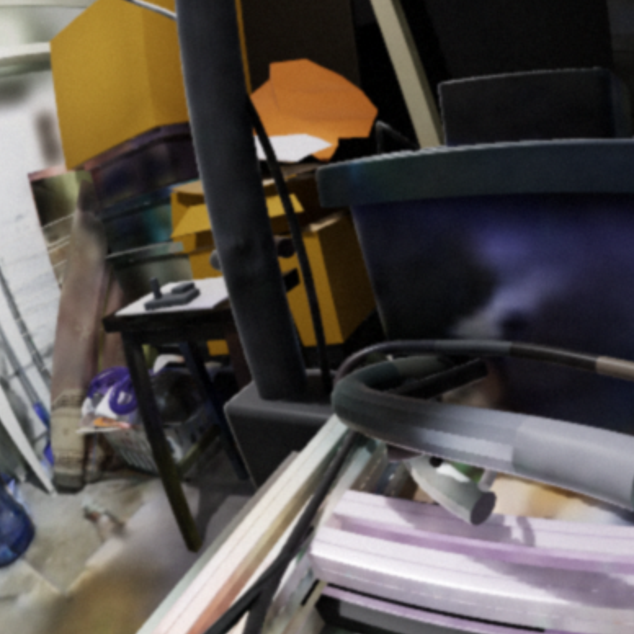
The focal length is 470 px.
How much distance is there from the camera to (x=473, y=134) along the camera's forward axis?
9.76 inches

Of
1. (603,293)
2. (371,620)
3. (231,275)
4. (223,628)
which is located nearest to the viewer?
(223,628)

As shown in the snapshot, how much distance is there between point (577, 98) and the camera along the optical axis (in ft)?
0.677

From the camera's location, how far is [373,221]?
0.721 ft

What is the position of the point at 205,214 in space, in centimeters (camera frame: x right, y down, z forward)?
(-32.8, -29.2, 131.0)

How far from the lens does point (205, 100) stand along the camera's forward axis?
24.1 cm

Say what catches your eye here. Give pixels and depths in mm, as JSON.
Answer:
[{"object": "dark rectangular bin", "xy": [350, 177], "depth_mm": 205}]

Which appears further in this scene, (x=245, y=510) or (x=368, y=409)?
(x=245, y=510)

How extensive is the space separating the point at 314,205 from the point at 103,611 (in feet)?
4.220

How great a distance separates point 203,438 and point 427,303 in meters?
1.203

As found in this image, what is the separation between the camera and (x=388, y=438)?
0.142 meters

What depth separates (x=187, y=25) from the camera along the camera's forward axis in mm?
228

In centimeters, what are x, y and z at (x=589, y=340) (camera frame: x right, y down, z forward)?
(12.1, 0.9, 18.4)

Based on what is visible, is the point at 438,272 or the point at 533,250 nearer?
the point at 533,250

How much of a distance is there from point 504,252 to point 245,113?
165 mm

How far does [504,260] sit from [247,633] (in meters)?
0.173

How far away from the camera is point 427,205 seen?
0.657ft

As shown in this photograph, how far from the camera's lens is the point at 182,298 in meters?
0.932
